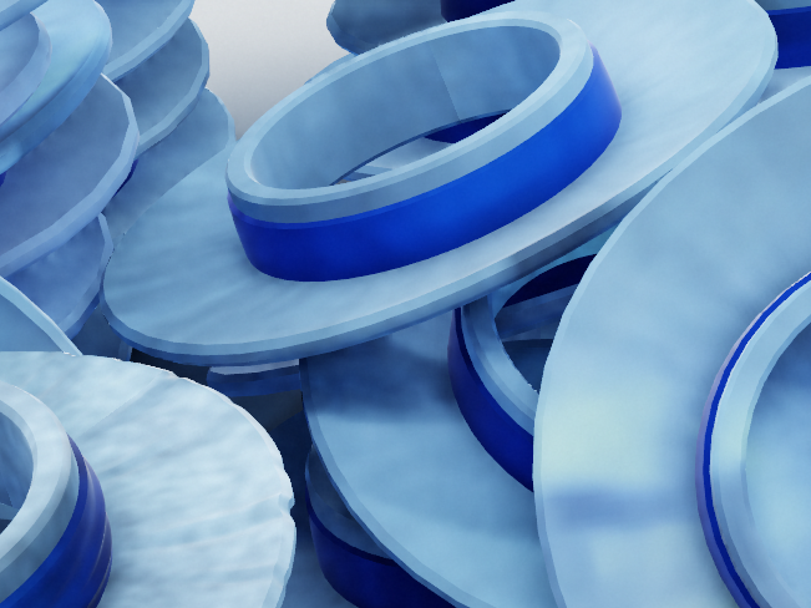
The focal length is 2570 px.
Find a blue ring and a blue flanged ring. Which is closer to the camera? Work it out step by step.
Blue ring: pixel (289, 246), depth ~ 46.5 cm
Blue flanged ring: pixel (645, 563), depth ~ 41.5 cm
Compare the depths: 41.5 < 46.5
Closer to the camera: blue flanged ring
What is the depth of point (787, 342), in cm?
40.1
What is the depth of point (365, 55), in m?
0.516
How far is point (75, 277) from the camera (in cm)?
51.3
